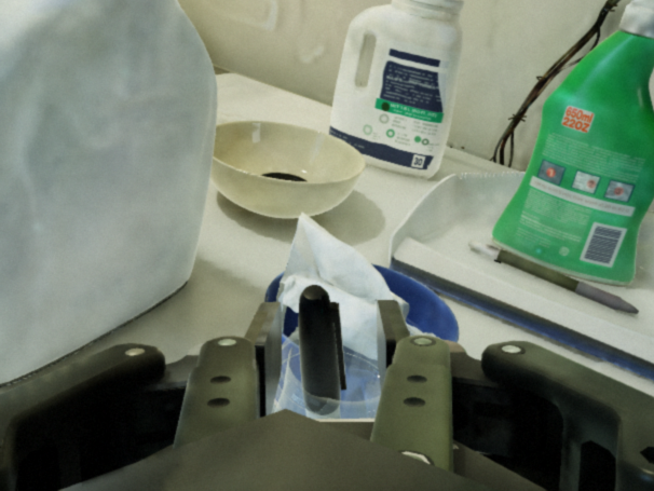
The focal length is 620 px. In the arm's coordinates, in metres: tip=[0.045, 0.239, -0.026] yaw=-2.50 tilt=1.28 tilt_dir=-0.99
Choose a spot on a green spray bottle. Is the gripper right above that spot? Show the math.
Green spray bottle: at (597, 132)
Where the gripper would land: (316, 395)
Gap right in the picture ≈ 0.206 m
Gap up in the picture ≈ 0.316 m
Picture right, in the arm's axes = (cos(yaw), sin(yaw)) = (cos(-2.50), sin(-2.50)) = (-0.801, -0.598)
Picture up, in the arm's axes = (-sin(yaw), cos(yaw)) = (0.598, -0.801)
Move = gap right × picture right + gap up × picture up = 0.206 × (-0.801, -0.598) + 0.316 × (0.598, -0.801) = (0.024, -0.376) m
Goal = tip + move = (0.045, 0.239) + (0.024, -0.376) = (0.069, -0.137) m
Length of the move = √(0.024² + (-0.376)²) = 0.377 m
Lined up (within 0.02 m)? 0.377 ≥ 0.02, so no
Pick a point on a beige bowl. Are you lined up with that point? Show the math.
Beige bowl: at (266, 195)
Where the gripper would land: (316, 395)
Gap right in the picture ≈ -0.040 m
Gap up in the picture ≈ 0.293 m
Picture right, in the arm's axes = (cos(yaw), sin(yaw)) = (cos(-2.50), sin(-2.50)) = (-0.801, -0.598)
Picture up, in the arm's axes = (-sin(yaw), cos(yaw)) = (0.598, -0.801)
Move = gap right × picture right + gap up × picture up = -0.040 × (-0.801, -0.598) + 0.293 × (0.598, -0.801) = (0.207, -0.211) m
Goal = tip + move = (0.045, 0.239) + (0.207, -0.211) = (0.252, 0.028) m
Length of the move = √(0.207² + (-0.211)²) = 0.296 m
Lined up (within 0.02 m)? 0.296 ≥ 0.02, so no
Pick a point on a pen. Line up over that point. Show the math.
Pen: at (521, 264)
Where the gripper would land: (316, 395)
Gap right in the picture ≈ 0.176 m
Gap up in the picture ≈ 0.296 m
Picture right, in the arm's axes = (cos(yaw), sin(yaw)) = (cos(-2.50), sin(-2.50)) = (-0.801, -0.598)
Picture up, in the arm's axes = (-sin(yaw), cos(yaw)) = (0.598, -0.801)
Move = gap right × picture right + gap up × picture up = 0.176 × (-0.801, -0.598) + 0.296 × (0.598, -0.801) = (0.036, -0.342) m
Goal = tip + move = (0.045, 0.239) + (0.036, -0.342) = (0.081, -0.103) m
Length of the move = √(0.036² + (-0.342)²) = 0.344 m
Lined up before the move (within 0.02 m)? 0.344 ≥ 0.02, so no
